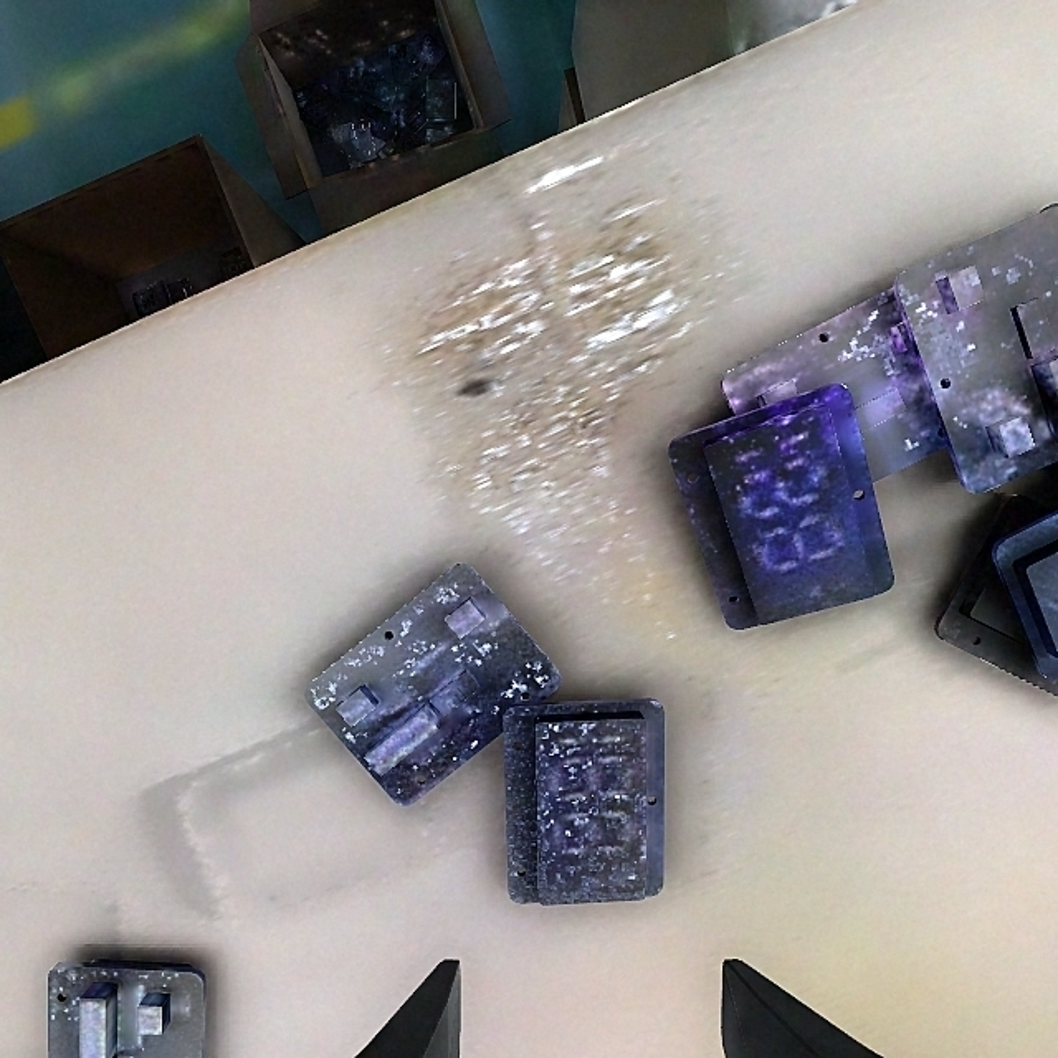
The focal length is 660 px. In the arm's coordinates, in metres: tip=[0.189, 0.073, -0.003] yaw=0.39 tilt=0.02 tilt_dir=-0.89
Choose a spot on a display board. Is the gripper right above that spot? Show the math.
Display board: at (400, 695)
Where the gripper would land: (576, 885)
Error right in the image ≈ -0.036 m
Error up in the image ≈ 0.039 m
Image right, in the arm's axes = (cos(yaw), sin(yaw)) = (cos(0.39), sin(0.39)) = (0.925, 0.380)
Image up, in the arm's axes = (-sin(yaw), cos(yaw)) = (-0.380, 0.925)
Move = error right × image right + error up × image up = -0.036 × (0.925, 0.380) + 0.039 × (-0.380, 0.925) = (-0.048, 0.022) m
Target = tip + move = (0.189, 0.073) + (-0.048, 0.022) = (0.141, 0.095) m
Length of the move = √((-0.048)² + 0.022²) = 0.053 m
Lined up (within 0.02 m)? 0.053 ≥ 0.02, so no
